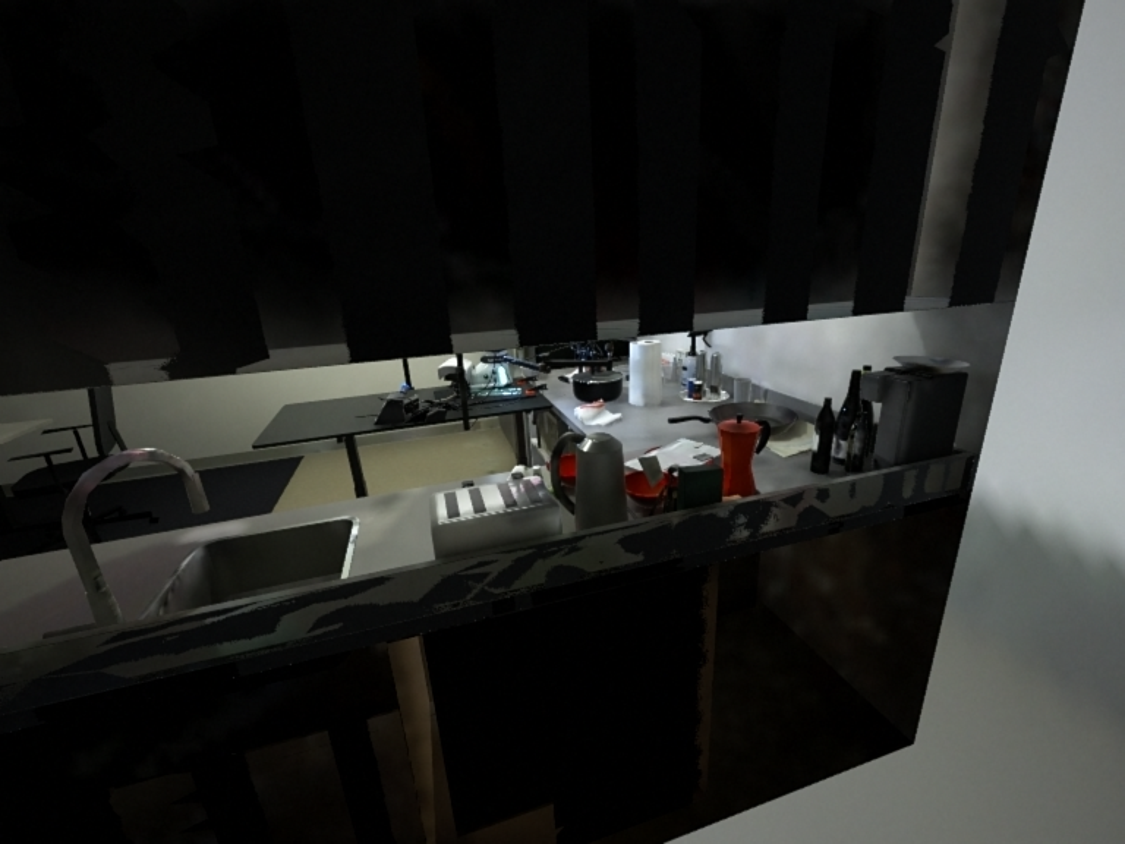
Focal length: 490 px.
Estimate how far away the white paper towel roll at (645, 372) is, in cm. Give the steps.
True size ≈ 29.8 cm
Opposite edges: (645, 340), (645, 407)
Apparent size = 407 - 340 = 67 px
Distance = focal length * true size / apparent size = 490 * 29.8 / 67 = 217.9 cm
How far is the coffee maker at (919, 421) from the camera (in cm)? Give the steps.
True size ≈ 23.7 cm
Opposite edges: (911, 369), (925, 459)
Apparent size = sqrt((925 - 911)^2 + (459 - 369)^2) = 91 px
Distance = focal length * true size / apparent size = 490 * 23.7 / 91 = 127.6 cm
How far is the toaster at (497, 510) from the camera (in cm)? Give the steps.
True size ≈ 25.1 cm
Opposite edges: (430, 524), (555, 499)
Apparent size = sqrt((555 - 430)^2 + (524 - 499)^2) = 127 px
Distance = focal length * true size / apparent size = 490 * 25.1 / 127 = 96.8 cm
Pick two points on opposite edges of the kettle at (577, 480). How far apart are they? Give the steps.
True size ≈ 18.6 cm
Opposite edges: (550, 483), (625, 477)
Apparent size = sqrt((625 - 550)^2 + (483 - 477)^2) = 75 px
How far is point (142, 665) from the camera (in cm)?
82.7
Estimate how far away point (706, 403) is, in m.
2.189
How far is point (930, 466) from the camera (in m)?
1.256
